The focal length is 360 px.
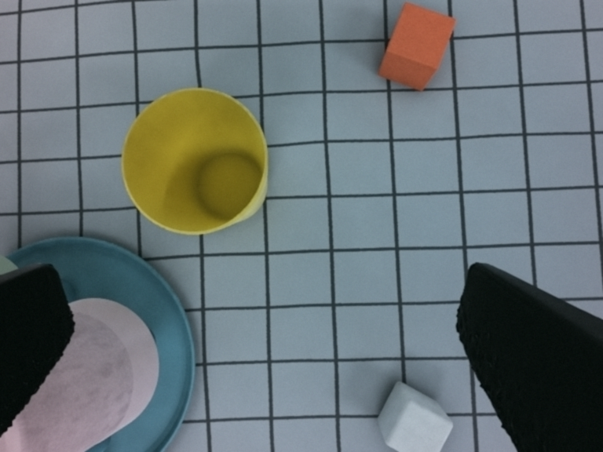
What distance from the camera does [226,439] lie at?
0.26m

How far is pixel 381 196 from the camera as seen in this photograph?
0.864 ft

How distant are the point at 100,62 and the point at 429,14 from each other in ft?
0.79

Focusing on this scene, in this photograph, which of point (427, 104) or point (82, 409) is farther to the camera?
point (427, 104)

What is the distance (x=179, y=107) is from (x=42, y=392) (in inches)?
5.79

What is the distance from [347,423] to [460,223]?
16.4 centimetres

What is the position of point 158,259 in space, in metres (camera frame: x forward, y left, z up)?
(0.267, 0.106, -0.025)

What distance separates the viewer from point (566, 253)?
25.6 cm

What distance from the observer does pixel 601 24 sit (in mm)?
264

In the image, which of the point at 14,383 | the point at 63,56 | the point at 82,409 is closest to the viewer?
the point at 14,383

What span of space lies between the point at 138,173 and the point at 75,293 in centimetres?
12.7

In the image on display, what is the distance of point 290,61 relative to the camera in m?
0.27

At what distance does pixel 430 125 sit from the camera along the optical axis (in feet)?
0.87

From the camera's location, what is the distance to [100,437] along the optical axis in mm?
171

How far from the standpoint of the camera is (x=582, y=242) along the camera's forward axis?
0.26 m

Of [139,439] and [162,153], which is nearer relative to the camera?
[162,153]

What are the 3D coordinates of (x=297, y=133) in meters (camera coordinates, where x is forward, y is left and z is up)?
(0.268, 0.003, 0.069)
